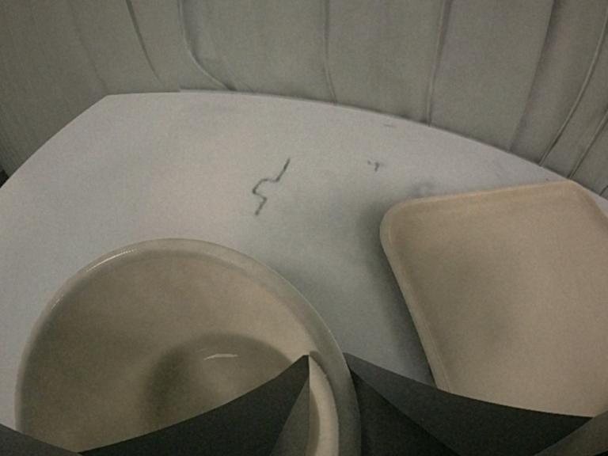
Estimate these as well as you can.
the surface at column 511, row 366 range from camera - 11.7 cm
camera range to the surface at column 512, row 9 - 14.9 cm
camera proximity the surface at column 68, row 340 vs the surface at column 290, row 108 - the surface at column 68, row 340
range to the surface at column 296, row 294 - 6.1 cm
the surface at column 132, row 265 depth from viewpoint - 7.1 cm
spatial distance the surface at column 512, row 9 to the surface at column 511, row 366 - 30.3 cm
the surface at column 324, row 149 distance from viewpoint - 25.0 cm
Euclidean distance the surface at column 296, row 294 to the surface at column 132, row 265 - 5.1 cm
